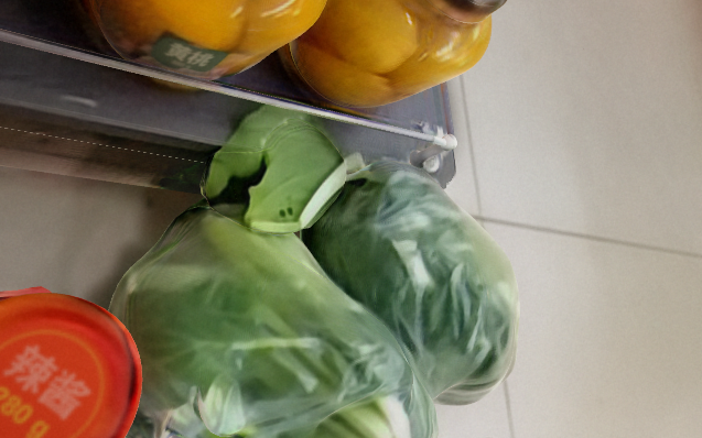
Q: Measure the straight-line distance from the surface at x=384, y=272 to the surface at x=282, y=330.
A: 0.098 meters
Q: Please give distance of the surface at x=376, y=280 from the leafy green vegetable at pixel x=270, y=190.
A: 0.094 meters
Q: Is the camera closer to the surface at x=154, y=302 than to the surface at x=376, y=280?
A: yes
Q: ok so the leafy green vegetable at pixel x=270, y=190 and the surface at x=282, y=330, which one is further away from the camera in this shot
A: the leafy green vegetable at pixel x=270, y=190
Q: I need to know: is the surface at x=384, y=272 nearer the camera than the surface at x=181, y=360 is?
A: no
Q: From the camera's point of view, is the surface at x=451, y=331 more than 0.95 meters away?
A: no
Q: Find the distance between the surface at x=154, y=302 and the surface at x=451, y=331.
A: 0.205 meters
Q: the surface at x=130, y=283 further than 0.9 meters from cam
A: no
